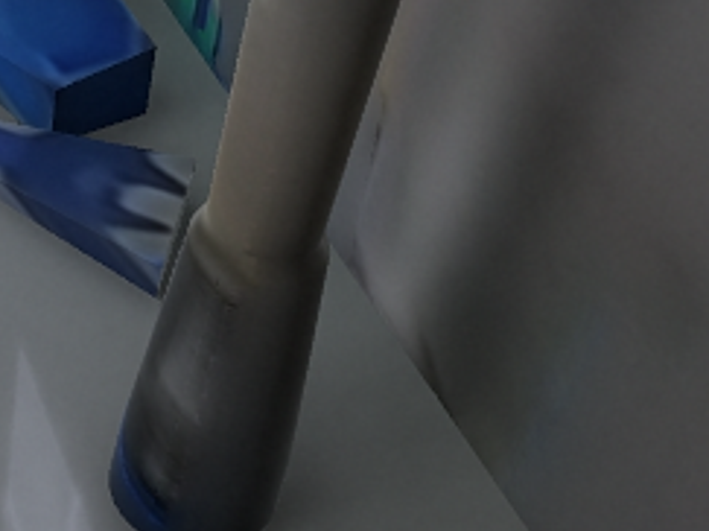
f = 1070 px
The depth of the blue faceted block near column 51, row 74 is 410 millimetres.
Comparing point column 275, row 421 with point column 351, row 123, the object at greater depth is point column 275, row 421.
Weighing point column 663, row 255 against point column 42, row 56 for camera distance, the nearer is point column 663, row 255.
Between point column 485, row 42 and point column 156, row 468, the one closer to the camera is point column 156, row 468.
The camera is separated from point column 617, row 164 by 288 millimetres.
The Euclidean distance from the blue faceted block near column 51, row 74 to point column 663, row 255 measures 246 millimetres.
